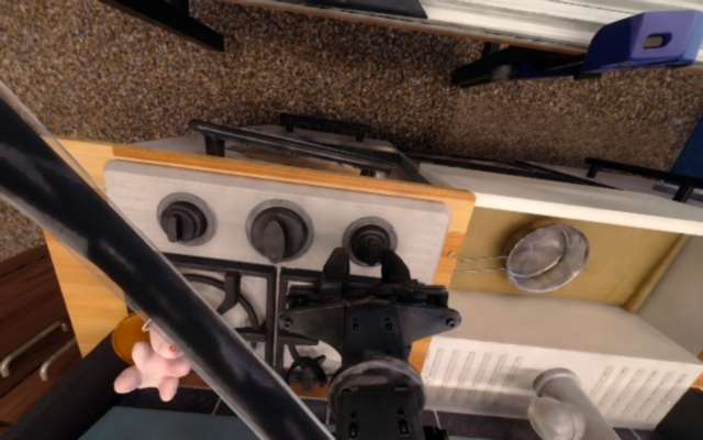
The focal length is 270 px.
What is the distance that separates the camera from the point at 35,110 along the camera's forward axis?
0.704m

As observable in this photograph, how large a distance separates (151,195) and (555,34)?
31.8 cm

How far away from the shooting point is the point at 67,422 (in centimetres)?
23.6

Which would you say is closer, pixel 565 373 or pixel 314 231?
pixel 314 231

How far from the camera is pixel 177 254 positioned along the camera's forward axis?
242mm

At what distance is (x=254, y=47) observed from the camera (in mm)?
651

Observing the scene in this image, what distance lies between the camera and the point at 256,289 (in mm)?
257

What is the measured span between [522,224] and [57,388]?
501 mm

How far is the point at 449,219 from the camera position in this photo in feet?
0.765

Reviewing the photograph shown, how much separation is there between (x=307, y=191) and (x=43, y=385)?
0.564 m

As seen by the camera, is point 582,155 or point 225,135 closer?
point 225,135

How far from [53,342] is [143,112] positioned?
1.792 feet

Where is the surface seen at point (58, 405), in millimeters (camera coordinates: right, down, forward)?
(-245, 155, 226)

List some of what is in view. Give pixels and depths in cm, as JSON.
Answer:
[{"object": "oven door", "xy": [347, 141], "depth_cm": 56.2}, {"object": "stove knob", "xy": [364, 239], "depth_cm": 22.1}]

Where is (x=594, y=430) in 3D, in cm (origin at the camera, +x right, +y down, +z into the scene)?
(23.2, 20.1, 25.8)

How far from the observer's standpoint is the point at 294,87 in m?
0.682

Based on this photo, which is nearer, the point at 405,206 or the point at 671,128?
the point at 405,206

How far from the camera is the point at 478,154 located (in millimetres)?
742
